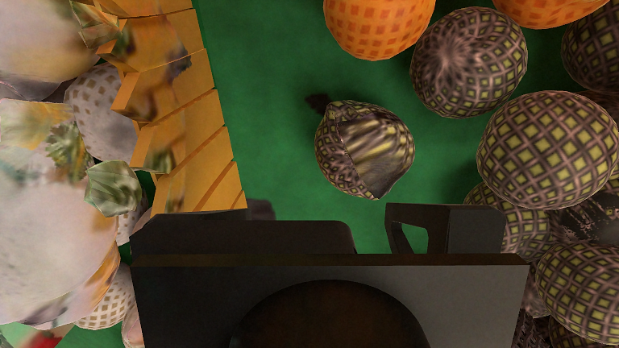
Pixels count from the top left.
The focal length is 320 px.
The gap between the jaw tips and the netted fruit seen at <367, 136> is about 3 inches.
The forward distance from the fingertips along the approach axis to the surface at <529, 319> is 2 inches.
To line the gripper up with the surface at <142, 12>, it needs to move 4 inches left.
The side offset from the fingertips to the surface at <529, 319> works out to 7 inches right.
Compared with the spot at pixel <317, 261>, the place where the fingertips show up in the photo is higher.
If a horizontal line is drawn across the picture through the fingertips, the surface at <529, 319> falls below it.
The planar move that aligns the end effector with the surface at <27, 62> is 7 inches left and 3 inches up.
